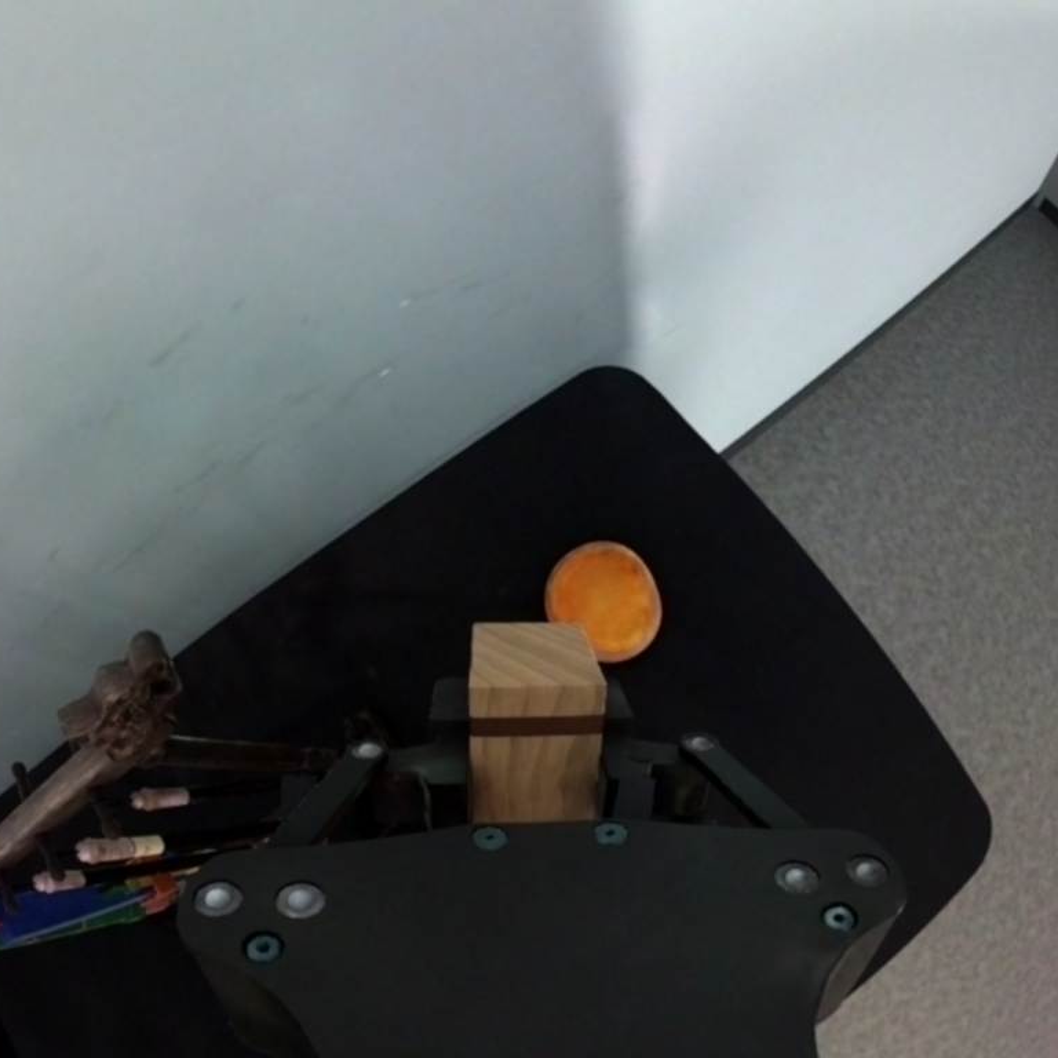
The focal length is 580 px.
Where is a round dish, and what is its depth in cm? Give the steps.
Location: (582, 577)
Opposite edges: (559, 560), (652, 637)
Size in pixels = sqrt((652 - 559)**2 + (637 - 560)**2) = 121 px
True size ~ 10.3 cm
Distance from the camera = focal length * true size / size in pixels = 580 * 10.3 / 121 = 49.4 cm
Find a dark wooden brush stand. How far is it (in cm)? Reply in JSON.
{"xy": [127, 707], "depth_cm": 13.8}
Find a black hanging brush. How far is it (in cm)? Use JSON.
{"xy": [181, 795], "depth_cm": 18.7}
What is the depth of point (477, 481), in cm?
54.9
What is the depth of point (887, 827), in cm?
36.7
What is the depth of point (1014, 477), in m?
1.12
